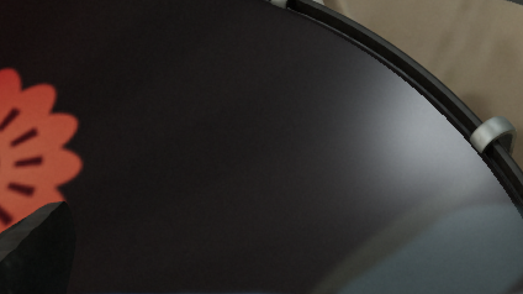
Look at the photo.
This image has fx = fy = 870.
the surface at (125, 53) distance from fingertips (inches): 6.2
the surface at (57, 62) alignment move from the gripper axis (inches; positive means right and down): (-3.3, 1.0)
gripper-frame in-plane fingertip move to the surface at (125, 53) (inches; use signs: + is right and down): (-2.4, 0.9)
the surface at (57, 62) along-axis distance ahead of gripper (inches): 5.7
